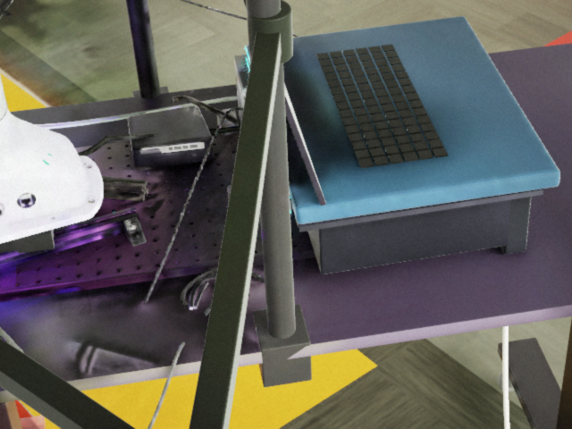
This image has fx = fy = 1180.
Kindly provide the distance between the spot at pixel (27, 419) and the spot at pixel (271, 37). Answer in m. 1.36
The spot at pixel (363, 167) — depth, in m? 1.46
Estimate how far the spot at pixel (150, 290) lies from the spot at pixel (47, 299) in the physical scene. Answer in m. 0.13
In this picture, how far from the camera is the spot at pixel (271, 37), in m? 1.14
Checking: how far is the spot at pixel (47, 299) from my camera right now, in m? 1.49
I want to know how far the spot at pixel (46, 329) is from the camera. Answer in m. 1.45
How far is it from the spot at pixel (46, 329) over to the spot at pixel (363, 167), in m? 0.44
